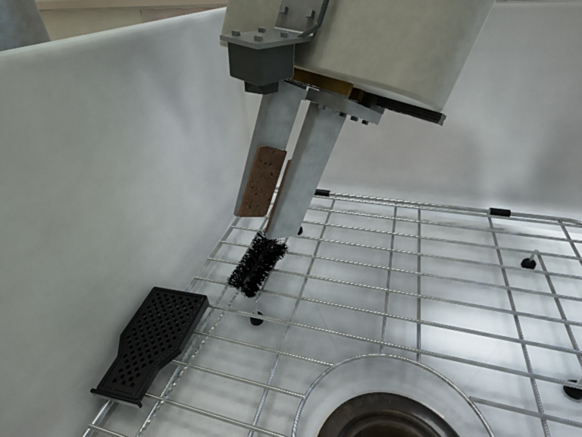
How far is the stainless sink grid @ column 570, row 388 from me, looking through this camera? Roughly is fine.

approximately 10 inches

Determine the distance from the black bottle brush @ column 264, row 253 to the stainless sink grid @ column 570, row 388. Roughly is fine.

approximately 10 inches

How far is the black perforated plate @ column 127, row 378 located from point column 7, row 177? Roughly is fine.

approximately 6 inches

